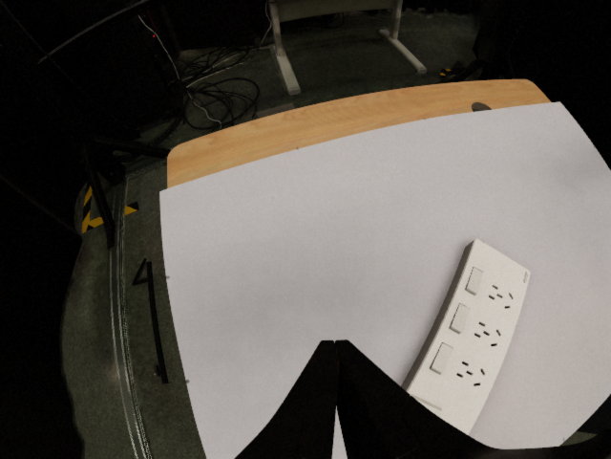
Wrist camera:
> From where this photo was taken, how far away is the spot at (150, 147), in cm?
about 114.8 cm
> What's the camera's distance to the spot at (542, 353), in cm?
about 24.5 cm
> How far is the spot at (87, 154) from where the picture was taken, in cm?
about 94.0 cm
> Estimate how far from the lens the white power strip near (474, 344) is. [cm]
about 24.0 cm
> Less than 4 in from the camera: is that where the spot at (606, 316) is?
no
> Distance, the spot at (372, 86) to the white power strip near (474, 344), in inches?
about 57.1 in
